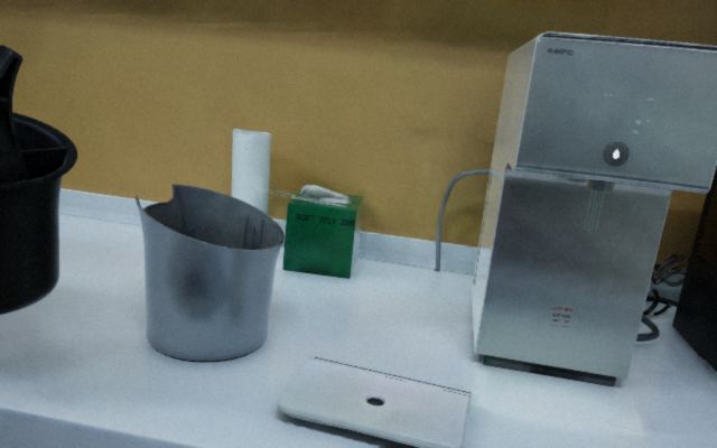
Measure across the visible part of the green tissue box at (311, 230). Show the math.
Physical size ≈ 12.5 cm
Edges: (308, 273), (315, 198)
Size in the image = √((315 − 308)² + (273 − 198)²) = 75 px
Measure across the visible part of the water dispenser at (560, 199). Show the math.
Physical size ≈ 22.6 cm
Edges: (487, 188), (666, 216)
Size in the image = √((666 − 487)² + (216 − 188)²) = 181 px
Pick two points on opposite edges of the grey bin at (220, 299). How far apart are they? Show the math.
Physical size ≈ 14.6 cm
Edges: (144, 276), (275, 266)
Size in the image = √((275 − 144)² + (276 − 266)²) = 131 px
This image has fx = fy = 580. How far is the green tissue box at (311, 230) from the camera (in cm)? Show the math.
Depth = focal length × physical size ÷ size in the image = 580 × 12.5 ÷ 75 = 96.7 cm
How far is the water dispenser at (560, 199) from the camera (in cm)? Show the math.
Depth = focal length × physical size ÷ size in the image = 580 × 22.6 ÷ 181 = 72.4 cm
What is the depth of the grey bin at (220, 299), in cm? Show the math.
Depth = focal length × physical size ÷ size in the image = 580 × 14.6 ÷ 131 = 64.6 cm
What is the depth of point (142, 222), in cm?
63.7
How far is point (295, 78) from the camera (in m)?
1.050
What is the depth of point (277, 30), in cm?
103.5
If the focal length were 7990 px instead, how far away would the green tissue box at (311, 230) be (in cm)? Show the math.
Depth = focal length × physical size ÷ size in the image = 7990 × 12.5 ÷ 75 = 1331.7 cm
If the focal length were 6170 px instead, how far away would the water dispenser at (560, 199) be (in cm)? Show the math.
Depth = focal length × physical size ÷ size in the image = 6170 × 22.6 ÷ 181 = 770.4 cm
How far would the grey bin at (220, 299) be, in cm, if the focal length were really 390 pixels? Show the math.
Depth = focal length × physical size ÷ size in the image = 390 × 14.6 ÷ 131 = 43.5 cm
